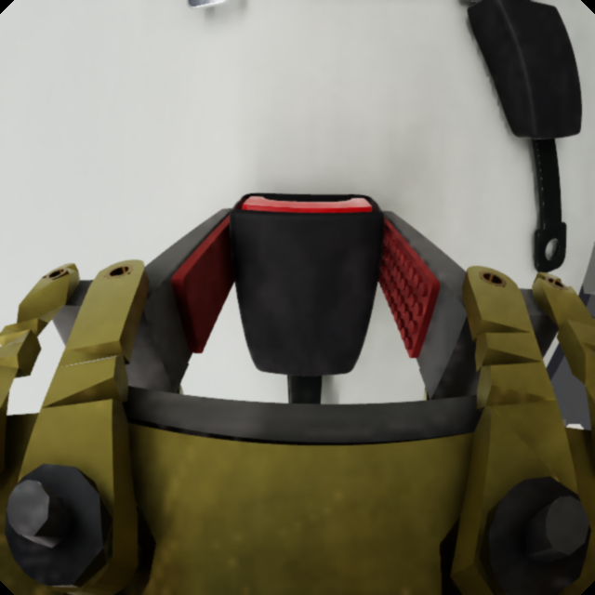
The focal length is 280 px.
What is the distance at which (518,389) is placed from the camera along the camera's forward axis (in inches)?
0.88

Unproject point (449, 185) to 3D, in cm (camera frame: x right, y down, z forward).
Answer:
(7.6, -5.6, 11.9)

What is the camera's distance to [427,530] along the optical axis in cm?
1.6

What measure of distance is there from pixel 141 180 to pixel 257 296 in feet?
0.313

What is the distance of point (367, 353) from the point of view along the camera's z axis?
0.165 m

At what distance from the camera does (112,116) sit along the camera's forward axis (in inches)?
4.19

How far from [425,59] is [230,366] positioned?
0.678 ft

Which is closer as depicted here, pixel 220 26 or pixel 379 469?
pixel 379 469

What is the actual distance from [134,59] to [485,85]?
18.1 cm

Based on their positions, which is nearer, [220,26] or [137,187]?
[220,26]

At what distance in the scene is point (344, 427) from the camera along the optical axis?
26mm

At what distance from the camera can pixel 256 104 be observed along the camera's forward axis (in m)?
0.107

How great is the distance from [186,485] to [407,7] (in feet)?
0.588

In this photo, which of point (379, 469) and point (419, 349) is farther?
point (419, 349)

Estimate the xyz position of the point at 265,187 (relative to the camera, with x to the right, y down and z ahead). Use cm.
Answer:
(-1.5, -5.2, 12.5)

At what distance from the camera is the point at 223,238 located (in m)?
0.083

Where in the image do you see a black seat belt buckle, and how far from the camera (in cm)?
(285, 317), 9.8 cm

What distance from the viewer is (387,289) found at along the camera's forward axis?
0.087 metres
